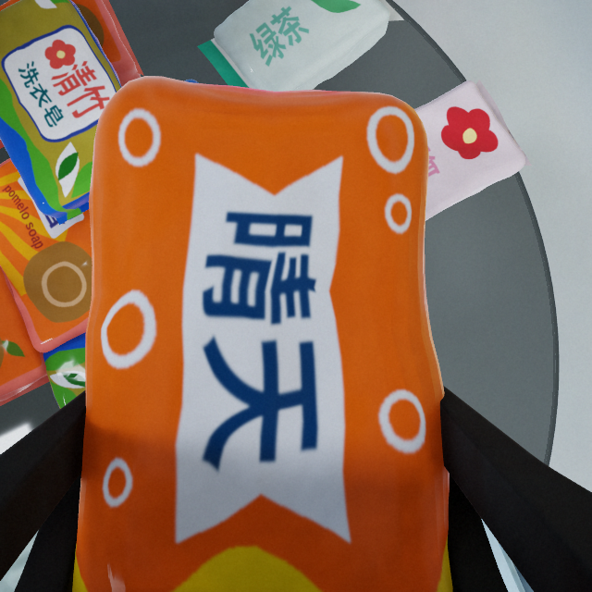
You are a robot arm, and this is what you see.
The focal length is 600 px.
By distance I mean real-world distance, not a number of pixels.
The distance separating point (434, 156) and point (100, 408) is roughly 30.0 cm.
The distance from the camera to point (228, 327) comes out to 9.6 cm.
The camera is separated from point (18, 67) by 30.8 cm.
